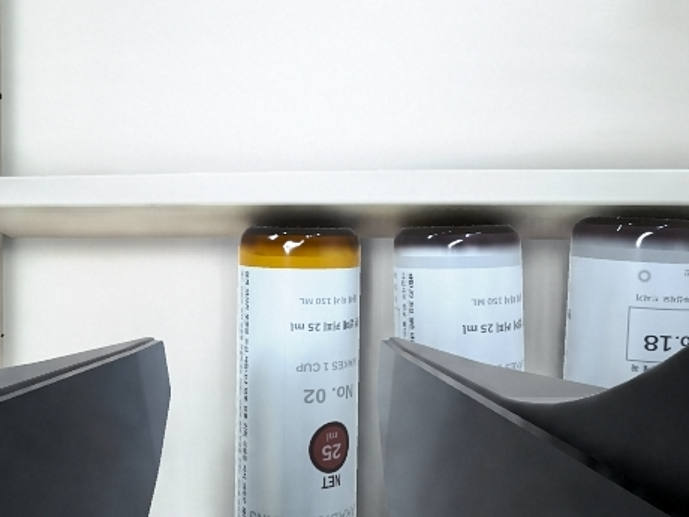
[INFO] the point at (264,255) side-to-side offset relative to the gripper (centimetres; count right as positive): -0.3
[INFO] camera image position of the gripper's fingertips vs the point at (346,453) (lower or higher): higher
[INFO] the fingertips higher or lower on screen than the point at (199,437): higher
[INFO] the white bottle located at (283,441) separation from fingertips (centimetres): 3.8
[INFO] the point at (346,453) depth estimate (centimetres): 15.8
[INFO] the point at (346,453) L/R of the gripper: right
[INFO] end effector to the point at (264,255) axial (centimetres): 3.5
